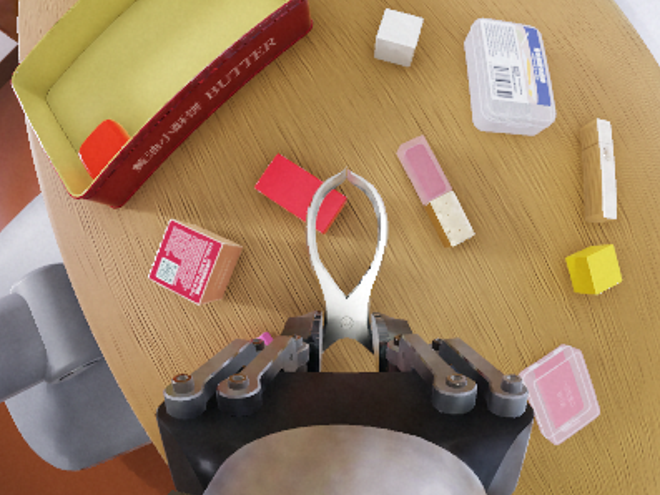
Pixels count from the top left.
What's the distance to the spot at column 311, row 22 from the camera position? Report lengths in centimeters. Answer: ~28.5 centimeters.
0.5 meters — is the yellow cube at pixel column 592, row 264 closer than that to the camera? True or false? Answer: True.
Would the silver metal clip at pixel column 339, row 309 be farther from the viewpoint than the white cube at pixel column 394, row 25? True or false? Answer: False.
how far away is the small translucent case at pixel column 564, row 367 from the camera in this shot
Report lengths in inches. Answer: ~9.5 inches.
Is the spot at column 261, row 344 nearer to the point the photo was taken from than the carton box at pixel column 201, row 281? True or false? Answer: True.
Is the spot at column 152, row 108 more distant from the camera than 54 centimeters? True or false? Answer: False.
